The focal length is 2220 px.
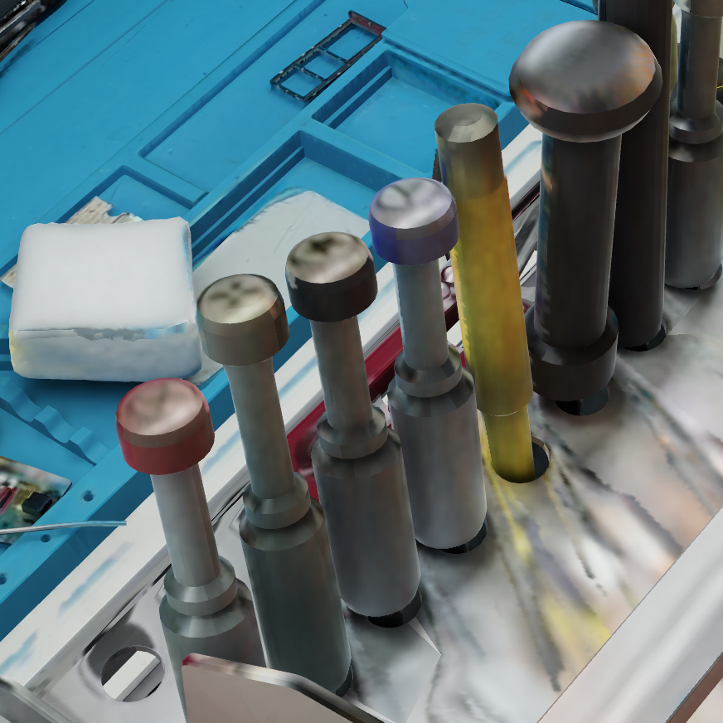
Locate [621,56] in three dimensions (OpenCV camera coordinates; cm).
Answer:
(4.4, -5.1, 37.5)

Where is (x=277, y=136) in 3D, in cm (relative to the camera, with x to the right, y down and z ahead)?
(-2.3, -6.2, 60.9)

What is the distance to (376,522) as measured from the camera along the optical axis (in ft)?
1.270

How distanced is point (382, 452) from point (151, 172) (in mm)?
246

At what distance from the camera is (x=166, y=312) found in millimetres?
543

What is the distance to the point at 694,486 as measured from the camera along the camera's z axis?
0.425 m

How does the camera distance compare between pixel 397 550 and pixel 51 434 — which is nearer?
pixel 397 550

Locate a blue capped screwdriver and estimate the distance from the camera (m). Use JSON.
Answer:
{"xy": [421, 229], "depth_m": 0.361}

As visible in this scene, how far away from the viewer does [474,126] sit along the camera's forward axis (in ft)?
1.208

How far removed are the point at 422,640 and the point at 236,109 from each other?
26.2 cm

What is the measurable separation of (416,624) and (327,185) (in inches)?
8.86

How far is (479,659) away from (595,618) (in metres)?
0.023

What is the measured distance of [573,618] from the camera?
0.407 meters

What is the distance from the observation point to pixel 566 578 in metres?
0.412

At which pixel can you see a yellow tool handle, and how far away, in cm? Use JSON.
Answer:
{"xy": [479, 299], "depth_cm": 39.3}

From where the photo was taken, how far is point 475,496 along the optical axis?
40.8cm

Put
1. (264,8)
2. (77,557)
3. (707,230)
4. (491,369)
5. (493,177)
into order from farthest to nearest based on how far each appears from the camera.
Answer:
(264,8)
(77,557)
(707,230)
(491,369)
(493,177)

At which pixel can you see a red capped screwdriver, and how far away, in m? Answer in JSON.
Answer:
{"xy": [169, 427], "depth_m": 0.333}

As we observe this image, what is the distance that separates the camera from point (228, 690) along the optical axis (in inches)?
13.01

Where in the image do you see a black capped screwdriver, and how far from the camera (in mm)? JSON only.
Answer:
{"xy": [367, 502], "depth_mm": 384}

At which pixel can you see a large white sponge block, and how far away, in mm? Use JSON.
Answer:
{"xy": [65, 317], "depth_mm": 541}

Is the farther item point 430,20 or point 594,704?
point 430,20
